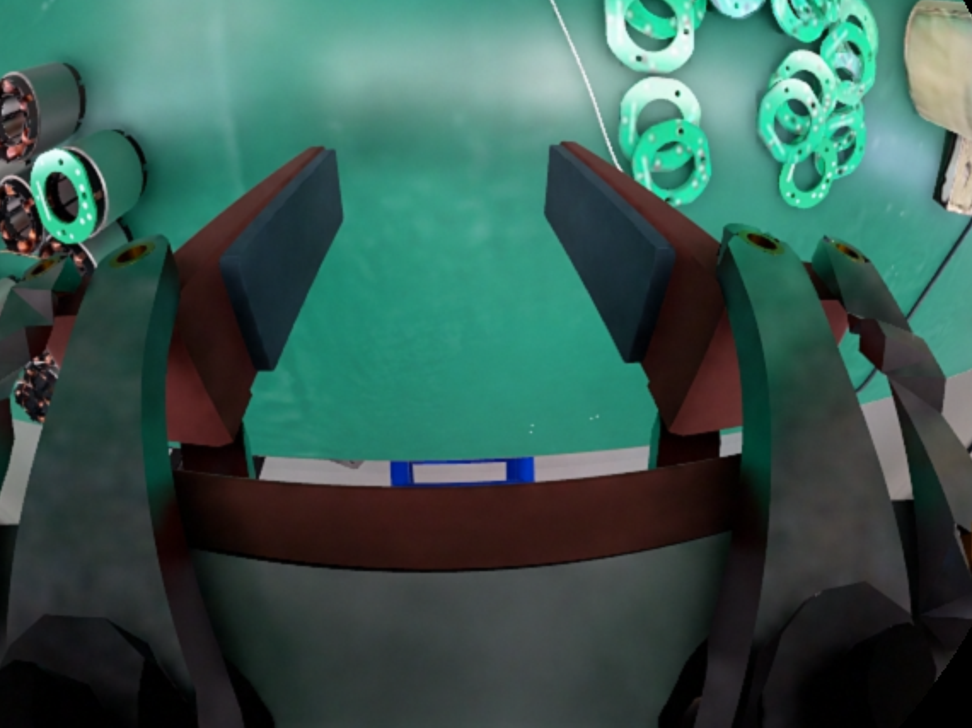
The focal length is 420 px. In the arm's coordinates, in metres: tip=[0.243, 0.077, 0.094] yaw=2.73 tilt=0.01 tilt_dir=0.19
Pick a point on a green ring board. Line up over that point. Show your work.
Green ring board: pixel (797, 63)
Where the gripper would land: (441, 129)
Gap right in the picture ≈ 0.165 m
Gap up in the picture ≈ 0.055 m
Picture right, in the arm's axes = (cos(yaw), sin(yaw)) = (cos(2.73), sin(2.73)) = (-0.916, 0.400)
Picture up, in the arm's axes = (-sin(yaw), cos(yaw)) = (-0.400, -0.916)
Move = gap right × picture right + gap up × picture up = 0.165 × (-0.916, 0.400) + 0.055 × (-0.400, -0.916) = (-0.173, 0.016) m
Target = tip + move = (0.243, 0.077) + (-0.173, 0.016) = (0.070, 0.093) m
Length of the move = √((-0.173)² + 0.016²) = 0.174 m
Lined up already (within 0.02 m)? 0.174 ≥ 0.02, so no
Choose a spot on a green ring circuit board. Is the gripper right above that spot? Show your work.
Green ring circuit board: pixel (785, 176)
Where the gripper would land: (441, 129)
Gap right in the picture ≈ 0.176 m
Gap up in the picture ≈ -0.004 m
Picture right, in the arm's axes = (cos(yaw), sin(yaw)) = (cos(2.73), sin(2.73)) = (-0.916, 0.400)
Picture up, in the arm's axes = (-sin(yaw), cos(yaw)) = (-0.400, -0.916)
Move = gap right × picture right + gap up × picture up = 0.176 × (-0.916, 0.400) + (-0.004) × (-0.400, -0.916) = (-0.160, 0.074) m
Target = tip + move = (0.243, 0.077) + (-0.160, 0.074) = (0.083, 0.151) m
Length of the move = √((-0.160)² + 0.074²) = 0.176 m
Lined up (within 0.02 m)? 0.176 ≥ 0.02, so no
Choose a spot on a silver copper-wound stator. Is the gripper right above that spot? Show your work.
Silver copper-wound stator: pixel (104, 173)
Where the gripper would land: (441, 129)
Gap right in the picture ≈ -0.141 m
Gap up in the picture ≈ 0.007 m, ignoring height (the point only appears below the landing spot because of the viewpoint)
Picture right, in the arm's axes = (cos(yaw), sin(yaw)) = (cos(2.73), sin(2.73)) = (-0.916, 0.400)
Picture up, in the arm's axes = (-sin(yaw), cos(yaw)) = (-0.400, -0.916)
Move = gap right × picture right + gap up × picture up = -0.141 × (-0.916, 0.400) + 0.007 × (-0.400, -0.916) = (0.126, -0.063) m
Target = tip + move = (0.243, 0.077) + (0.126, -0.063) = (0.369, 0.014) m
Length of the move = √(0.126² + (-0.063)²) = 0.141 m
Lined up (within 0.02 m)? 0.141 ≥ 0.02, so no
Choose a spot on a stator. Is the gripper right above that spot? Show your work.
Stator: pixel (50, 91)
Where the gripper would land: (441, 129)
Gap right in the picture ≈ -0.172 m
Gap up in the picture ≈ 0.052 m
Picture right, in the arm's axes = (cos(yaw), sin(yaw)) = (cos(2.73), sin(2.73)) = (-0.916, 0.400)
Picture up, in the arm's axes = (-sin(yaw), cos(yaw)) = (-0.400, -0.916)
Move = gap right × picture right + gap up × picture up = -0.172 × (-0.916, 0.400) + 0.052 × (-0.400, -0.916) = (0.137, -0.116) m
Target = tip + move = (0.243, 0.077) + (0.137, -0.116) = (0.380, -0.039) m
Length of the move = √(0.137² + (-0.116)²) = 0.180 m
Lined up (within 0.02 m)? 0.180 ≥ 0.02, so no
